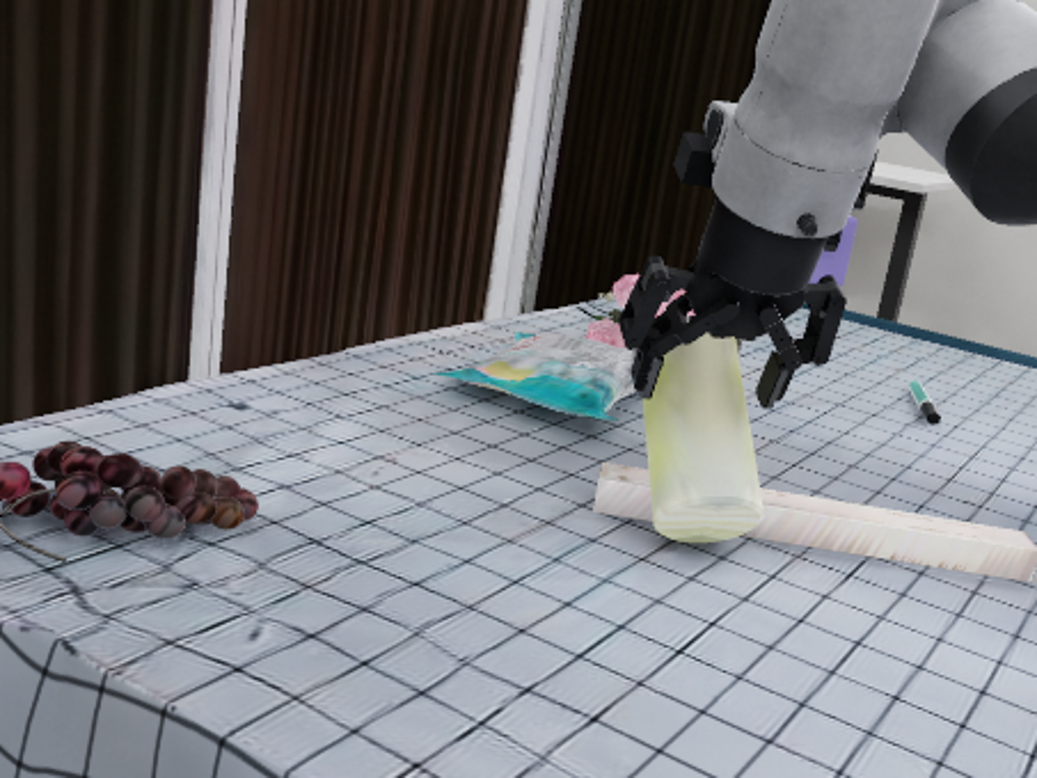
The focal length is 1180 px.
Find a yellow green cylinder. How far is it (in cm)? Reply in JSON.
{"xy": [722, 502], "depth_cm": 77.0}
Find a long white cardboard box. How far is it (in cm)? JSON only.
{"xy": [864, 520], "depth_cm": 85.0}
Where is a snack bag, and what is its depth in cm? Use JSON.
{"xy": [516, 371], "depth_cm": 107.3}
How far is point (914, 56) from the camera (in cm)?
65.2
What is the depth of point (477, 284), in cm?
149.7
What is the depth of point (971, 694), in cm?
68.0
